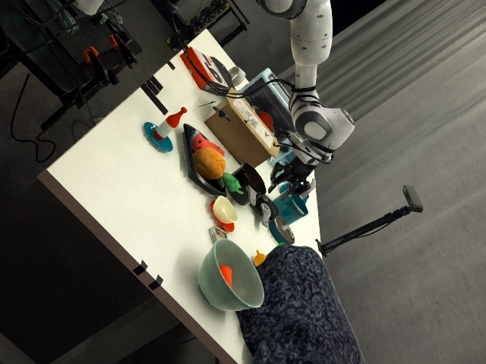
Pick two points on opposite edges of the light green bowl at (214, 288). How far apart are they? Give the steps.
Actual size ≈ 14.2 cm
Edges: (211, 248), (242, 310)
Size in the image = √((242 - 211)² + (310 - 248)²) = 69 px
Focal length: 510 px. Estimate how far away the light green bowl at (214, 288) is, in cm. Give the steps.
Distance from the camera = focal length · actual size / size in the image = 510 · 14.2 / 69 = 105.0 cm
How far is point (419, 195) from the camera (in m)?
2.320
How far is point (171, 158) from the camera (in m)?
1.362
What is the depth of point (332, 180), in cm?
309.0
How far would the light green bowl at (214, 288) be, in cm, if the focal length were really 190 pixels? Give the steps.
Distance from the camera = focal length · actual size / size in the image = 190 · 14.2 / 69 = 39.1 cm
